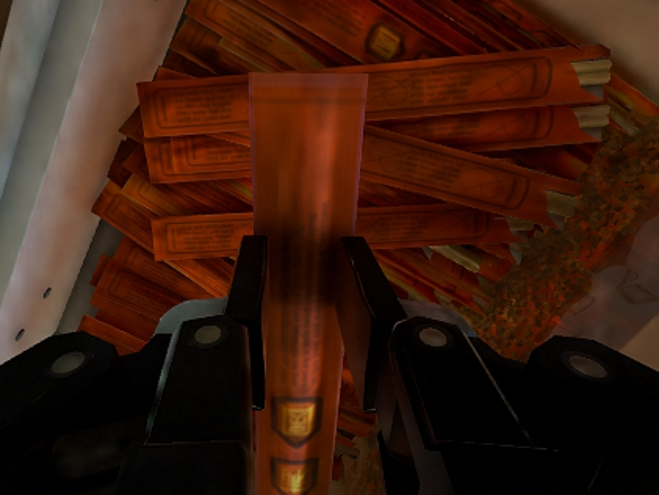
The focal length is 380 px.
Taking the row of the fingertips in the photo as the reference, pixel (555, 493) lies below it.
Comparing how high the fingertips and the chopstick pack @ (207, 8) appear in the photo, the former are lower.
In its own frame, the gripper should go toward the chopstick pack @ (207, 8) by 41 mm to the left and 79 mm up.
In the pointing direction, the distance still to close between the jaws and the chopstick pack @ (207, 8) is 128 mm.
